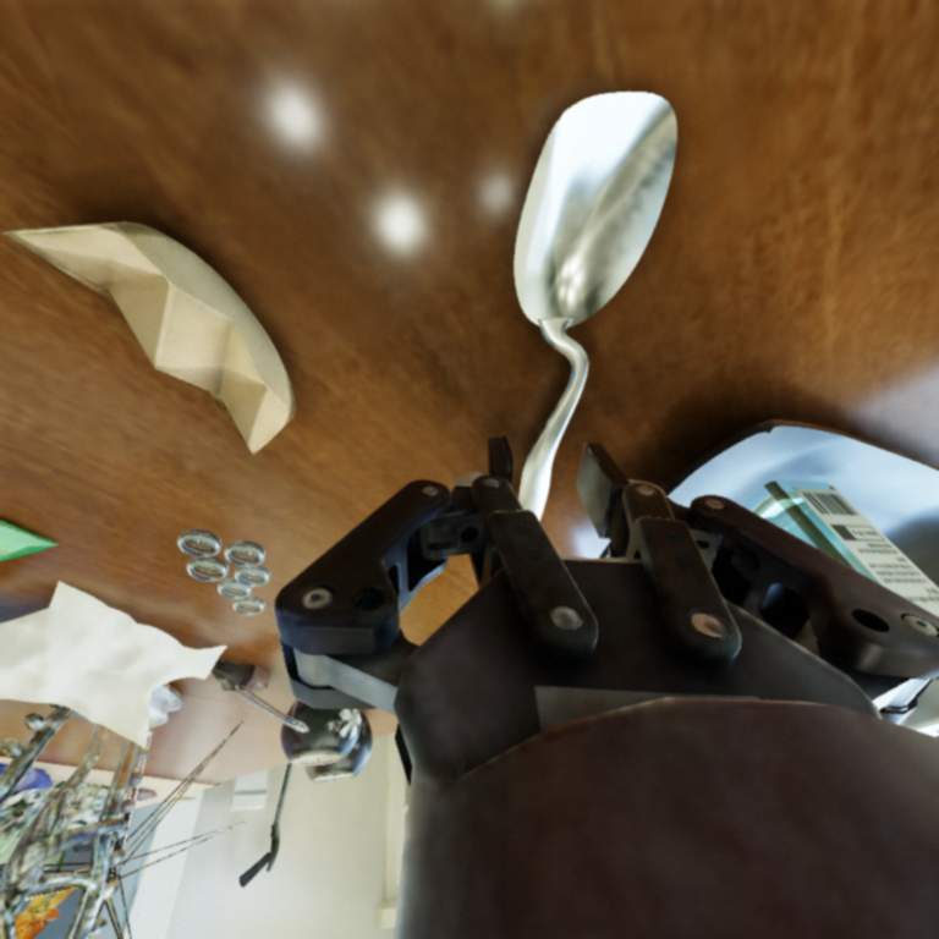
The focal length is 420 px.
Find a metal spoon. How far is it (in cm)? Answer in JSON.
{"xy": [567, 262], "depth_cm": 12.8}
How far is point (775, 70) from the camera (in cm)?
10.1
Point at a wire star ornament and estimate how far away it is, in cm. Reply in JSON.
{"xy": [215, 751], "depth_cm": 40.3}
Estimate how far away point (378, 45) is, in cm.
9.2
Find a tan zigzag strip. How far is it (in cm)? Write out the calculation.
Position in the image: (197, 305)
Endpoints: (137, 337), (204, 261)
Apparent size = √((204 - 137)² + (337 - 261)²) = 101 px
Physical size ≈ 2.8 cm
Distance = focal length × physical size / apparent size = 420 × 2.8 / 101 = 11.6 cm
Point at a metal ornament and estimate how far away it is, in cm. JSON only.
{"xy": [28, 847], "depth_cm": 23.9}
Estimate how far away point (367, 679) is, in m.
0.078
